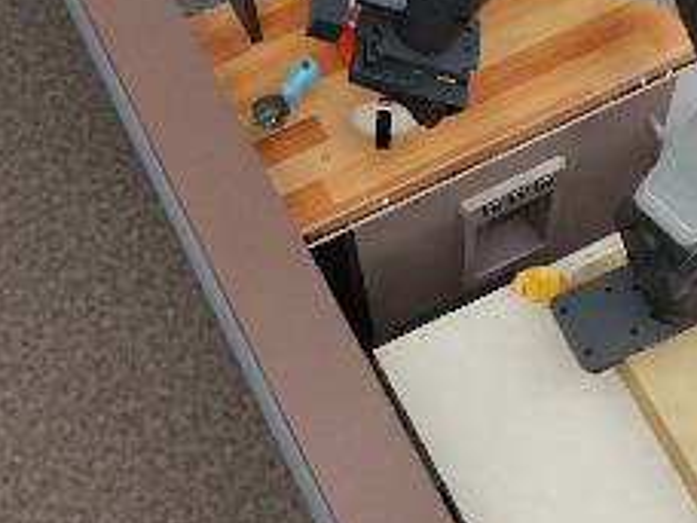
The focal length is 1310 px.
[INFO] the rice ball near (x=371, y=117) depth: 118 cm
[INFO] more distant of the point at (x=536, y=460) / the point at (x=81, y=215): the point at (x=81, y=215)
[INFO] measured depth of the point at (x=212, y=371): 163 cm
[INFO] est. distance the rice ball near (x=371, y=117) to the point at (x=536, y=460): 33 cm
[INFO] greater camera distance (the point at (x=411, y=84), the point at (x=191, y=4)): the point at (x=191, y=4)
